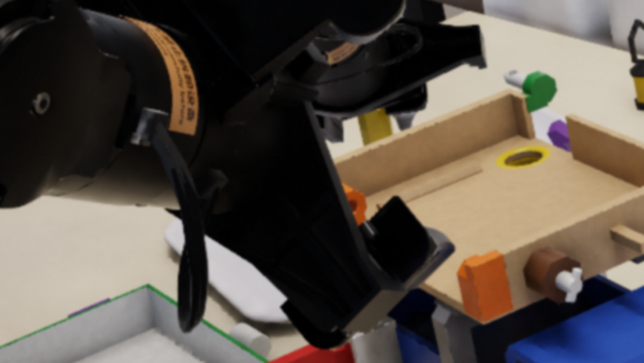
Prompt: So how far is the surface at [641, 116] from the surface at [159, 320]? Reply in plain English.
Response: Taking depth into account, the surface at [641, 116] and the surface at [159, 320] are 354 mm apart.

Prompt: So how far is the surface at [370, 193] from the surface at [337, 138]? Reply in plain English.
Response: Taking depth into account, the surface at [370, 193] and the surface at [337, 138] are 278 mm apart.

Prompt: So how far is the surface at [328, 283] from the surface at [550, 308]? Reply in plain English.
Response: Taking depth into account, the surface at [328, 283] and the surface at [550, 308] are 431 mm apart.

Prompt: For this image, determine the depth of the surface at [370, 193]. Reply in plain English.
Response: Along the camera's viewing axis, the surface at [370, 193] is 1182 mm out.

